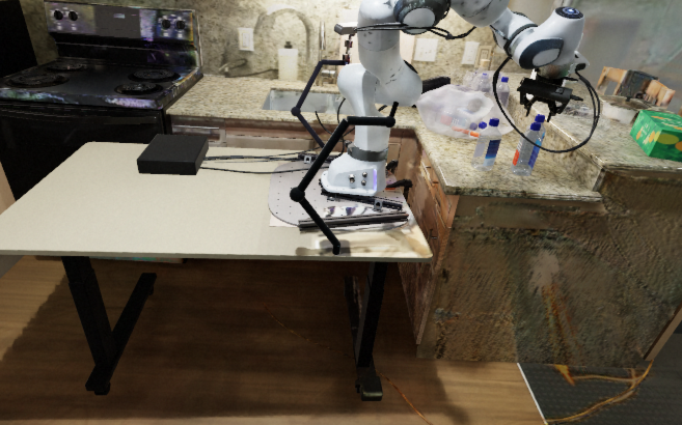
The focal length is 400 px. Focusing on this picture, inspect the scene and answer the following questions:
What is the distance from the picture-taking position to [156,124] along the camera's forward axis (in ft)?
5.513

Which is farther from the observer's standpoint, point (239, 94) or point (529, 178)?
point (239, 94)

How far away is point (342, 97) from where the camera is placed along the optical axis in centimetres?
218.0

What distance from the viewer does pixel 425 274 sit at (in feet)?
5.355

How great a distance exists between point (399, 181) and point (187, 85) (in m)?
1.220

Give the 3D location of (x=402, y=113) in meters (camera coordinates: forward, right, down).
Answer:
(1.905, 0.288, -0.468)

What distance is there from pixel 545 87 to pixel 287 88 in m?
1.358

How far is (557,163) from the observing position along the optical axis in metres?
1.534

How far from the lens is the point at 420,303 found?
65.80 inches

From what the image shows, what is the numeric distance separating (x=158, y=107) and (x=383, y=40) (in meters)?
1.094

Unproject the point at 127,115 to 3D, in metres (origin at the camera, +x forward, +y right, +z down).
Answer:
(1.655, -0.903, -0.409)

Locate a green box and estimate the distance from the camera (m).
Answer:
[648,128], 1.383 m

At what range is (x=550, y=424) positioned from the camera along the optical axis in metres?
1.579

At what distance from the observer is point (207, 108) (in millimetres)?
1768

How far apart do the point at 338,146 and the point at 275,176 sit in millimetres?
501

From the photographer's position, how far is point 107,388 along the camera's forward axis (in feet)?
4.925

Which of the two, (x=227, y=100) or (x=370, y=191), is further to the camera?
(x=227, y=100)
